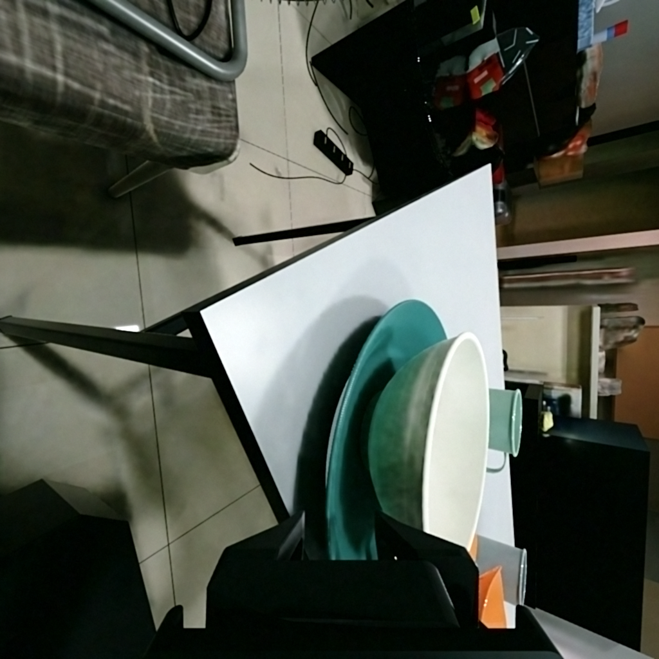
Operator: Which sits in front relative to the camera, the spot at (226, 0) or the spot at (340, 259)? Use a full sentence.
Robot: Looking at the spot at (226, 0) and the spot at (340, 259), the camera sits closer to the spot at (340, 259).
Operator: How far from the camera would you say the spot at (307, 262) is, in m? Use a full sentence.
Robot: Along the camera's viewing axis, the spot at (307, 262) is 0.211 m out.
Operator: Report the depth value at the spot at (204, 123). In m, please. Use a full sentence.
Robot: Judging by eye, the spot at (204, 123) is 0.484 m from the camera.
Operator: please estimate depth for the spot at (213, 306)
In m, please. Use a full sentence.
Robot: Along the camera's viewing axis, the spot at (213, 306) is 0.156 m out.
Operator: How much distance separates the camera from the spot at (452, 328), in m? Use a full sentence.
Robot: The spot at (452, 328) lies at roughly 0.480 m from the camera.
